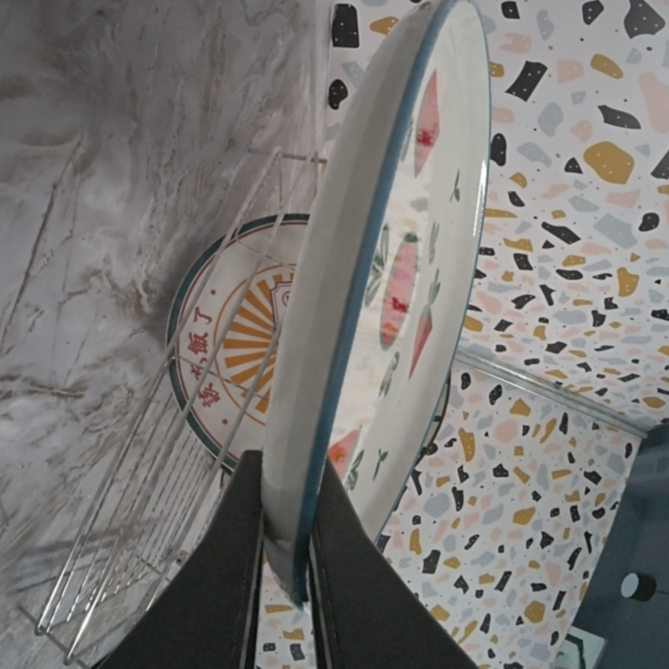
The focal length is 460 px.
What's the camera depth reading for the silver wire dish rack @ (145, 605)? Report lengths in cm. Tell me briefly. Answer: 19.7 cm or so.
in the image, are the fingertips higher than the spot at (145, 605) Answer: Yes.
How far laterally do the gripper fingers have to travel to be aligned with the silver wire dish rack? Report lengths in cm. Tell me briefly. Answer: For the silver wire dish rack: 6.7 cm left.
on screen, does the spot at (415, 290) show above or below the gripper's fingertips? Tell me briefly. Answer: In the image, the spot at (415, 290) is above the gripper's fingertips.
